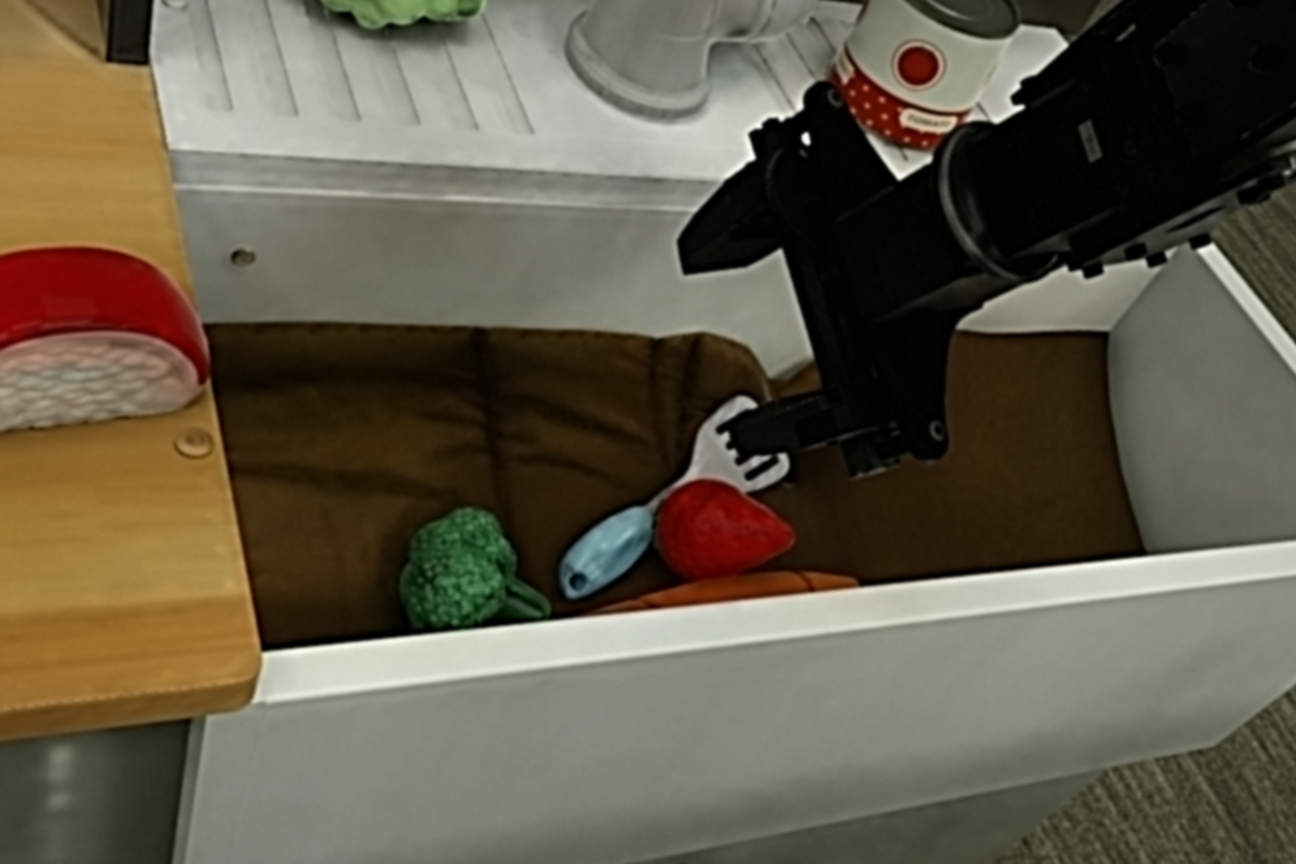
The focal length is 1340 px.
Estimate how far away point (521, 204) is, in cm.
39.7
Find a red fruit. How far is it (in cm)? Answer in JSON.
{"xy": [712, 533], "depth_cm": 42.7}
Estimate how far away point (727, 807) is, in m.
0.406
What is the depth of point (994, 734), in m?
0.433
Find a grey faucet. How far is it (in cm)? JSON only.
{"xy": [654, 14], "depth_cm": 41.1}
